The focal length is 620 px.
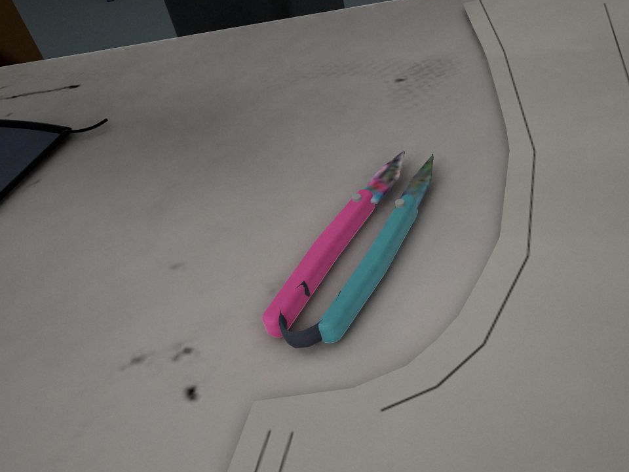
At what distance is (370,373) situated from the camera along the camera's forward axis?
16.5 cm

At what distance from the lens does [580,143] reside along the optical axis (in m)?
0.218

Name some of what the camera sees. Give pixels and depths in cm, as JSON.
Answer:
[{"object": "fabric panel", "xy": [12, 161], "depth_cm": 30.9}]

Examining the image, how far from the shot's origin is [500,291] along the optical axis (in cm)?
17.4

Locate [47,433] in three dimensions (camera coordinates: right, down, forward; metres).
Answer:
(-0.075, 0.056, 0.173)

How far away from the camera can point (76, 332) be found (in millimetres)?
203

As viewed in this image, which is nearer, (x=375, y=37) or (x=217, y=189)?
(x=217, y=189)

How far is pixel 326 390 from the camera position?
164 millimetres

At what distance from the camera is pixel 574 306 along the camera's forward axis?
0.164 meters

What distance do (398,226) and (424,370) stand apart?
53mm

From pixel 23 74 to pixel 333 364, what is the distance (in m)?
0.353

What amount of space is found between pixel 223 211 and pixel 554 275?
0.124m

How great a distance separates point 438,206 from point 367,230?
0.085 feet

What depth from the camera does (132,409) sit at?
17.3 centimetres

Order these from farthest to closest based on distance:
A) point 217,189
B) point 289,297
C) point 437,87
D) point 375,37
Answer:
point 375,37 → point 437,87 → point 217,189 → point 289,297

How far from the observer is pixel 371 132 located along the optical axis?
0.260 meters

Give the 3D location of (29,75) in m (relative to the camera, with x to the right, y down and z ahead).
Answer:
(-0.193, -0.109, 0.415)

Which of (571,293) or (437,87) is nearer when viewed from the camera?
(571,293)
